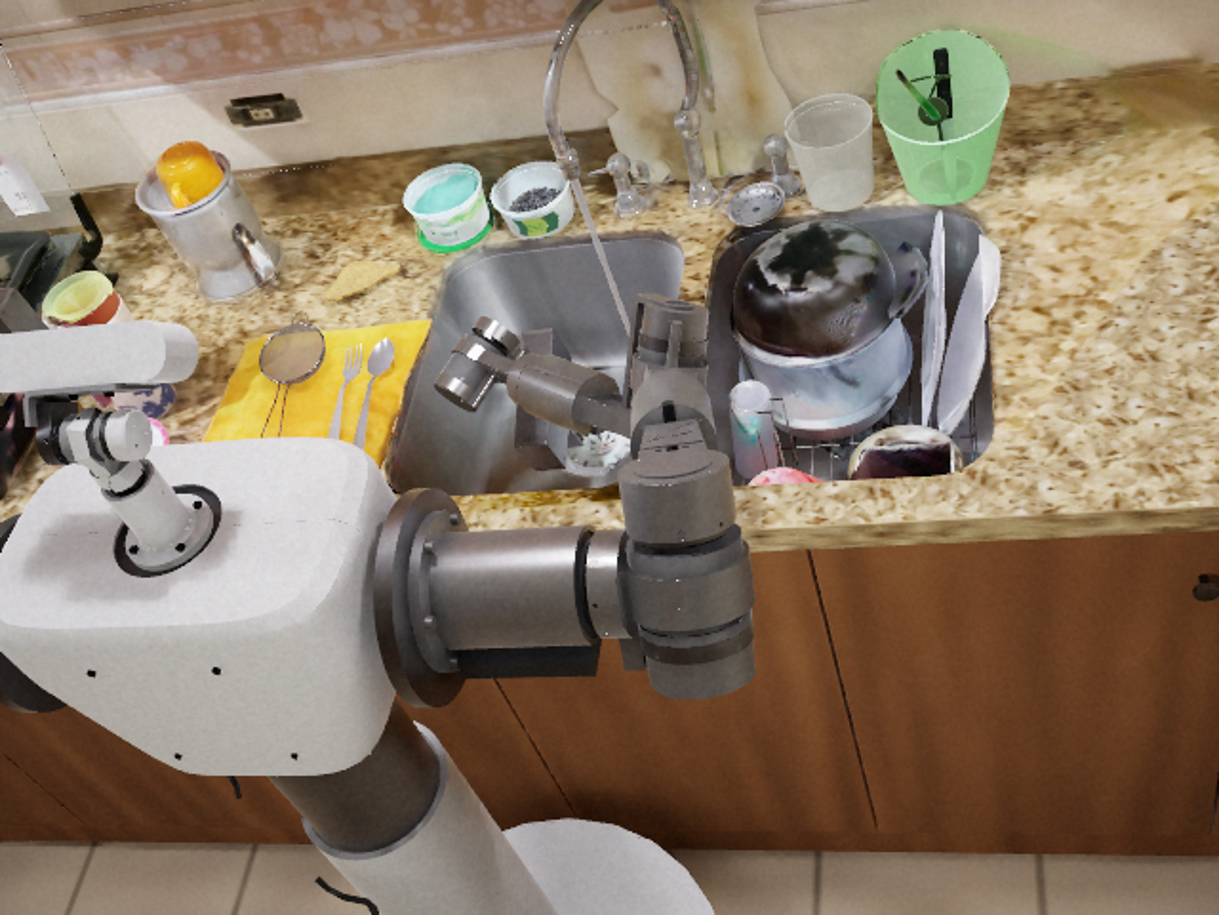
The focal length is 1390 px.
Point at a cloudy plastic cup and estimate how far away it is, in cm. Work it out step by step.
Pixel: (842, 182)
Edge pixels: (827, 93), (831, 211)
Apparent size = sqrt((831 - 827)^2 + (211 - 93)^2) = 118 px
True size: about 14.8 cm
Distance from the camera = focal length * true size / apparent size = 1390 * 14.8 / 118 = 174.3 cm
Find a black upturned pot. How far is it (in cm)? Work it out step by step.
Pixel: (781, 294)
Edge pixels: (740, 268), (893, 321)
Apparent size = sqrt((893 - 740)^2 + (321 - 268)^2) = 162 px
True size: about 20.2 cm
Distance from the camera = focal length * true size / apparent size = 1390 * 20.2 / 162 = 173.3 cm
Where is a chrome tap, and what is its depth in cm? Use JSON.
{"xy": [694, 147], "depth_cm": 180.8}
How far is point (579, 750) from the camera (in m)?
1.981
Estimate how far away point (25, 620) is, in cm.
106.7
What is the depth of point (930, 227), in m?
1.796
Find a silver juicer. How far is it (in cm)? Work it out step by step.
Pixel: (240, 246)
Edge pixels: (173, 247), (251, 200)
Apparent size = sqrt((251 - 173)^2 + (247 - 200)^2) = 91 px
True size: about 12.7 cm
Distance from the camera = focal length * true size / apparent size = 1390 * 12.7 / 91 = 194.0 cm
